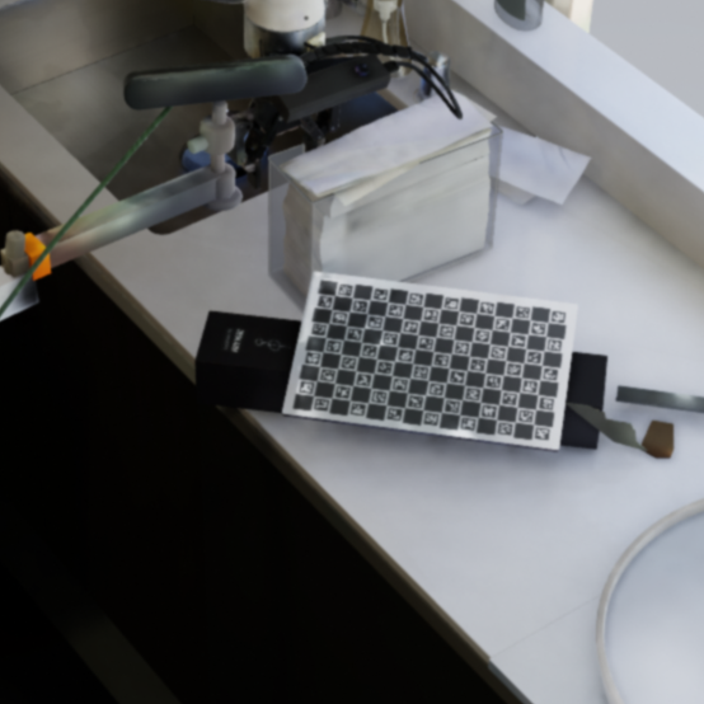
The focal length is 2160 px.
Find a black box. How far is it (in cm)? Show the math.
Location: (242, 351)
Edges: (195, 355), (292, 367)
Apparent size = sqrt((292 - 195)^2 + (367 - 355)^2) = 98 px
Real size: about 10.7 cm
Distance = focal length * real size / apparent size = 2160 * 10.7 / 98 = 235.8 cm
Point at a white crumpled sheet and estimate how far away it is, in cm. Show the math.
Location: (549, 173)
Edges: (525, 201), (545, 141)
Apparent size = sqrt((545 - 525)^2 + (201 - 141)^2) = 63 px
Real size: about 7.9 cm
Distance = focal length * real size / apparent size = 2160 * 7.9 / 63 = 270.9 cm
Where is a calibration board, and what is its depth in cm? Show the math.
Location: (386, 367)
Edges: (297, 342), (567, 378)
Apparent size = sqrt((567 - 297)^2 + (378 - 342)^2) = 272 px
Real size: about 30.0 cm
Distance = focal length * real size / apparent size = 2160 * 30.0 / 272 = 238.2 cm
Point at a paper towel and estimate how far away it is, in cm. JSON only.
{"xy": [385, 142], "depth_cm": 246.9}
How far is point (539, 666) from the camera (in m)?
2.170
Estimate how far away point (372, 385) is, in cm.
235.1
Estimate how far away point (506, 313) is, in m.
2.404
